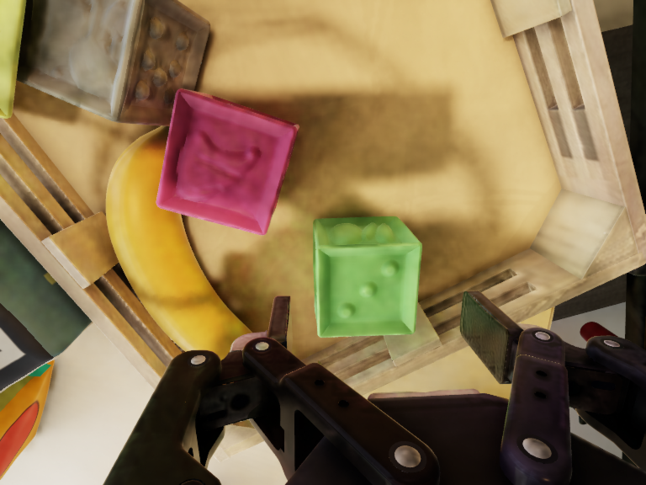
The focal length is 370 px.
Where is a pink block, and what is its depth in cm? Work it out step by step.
Position in the image: (239, 162)
Endpoints: (166, 146), (284, 178)
Apparent size = √((284 - 166)² + (178 - 146)²) = 122 px
Real size ≈ 5.3 cm
Depth = focal length × real size / apparent size = 370 × 5.3 / 122 = 16.1 cm
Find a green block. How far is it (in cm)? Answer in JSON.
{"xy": [380, 249], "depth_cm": 18.4}
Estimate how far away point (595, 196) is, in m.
0.206
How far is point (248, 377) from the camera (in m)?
0.110
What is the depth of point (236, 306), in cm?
25.1
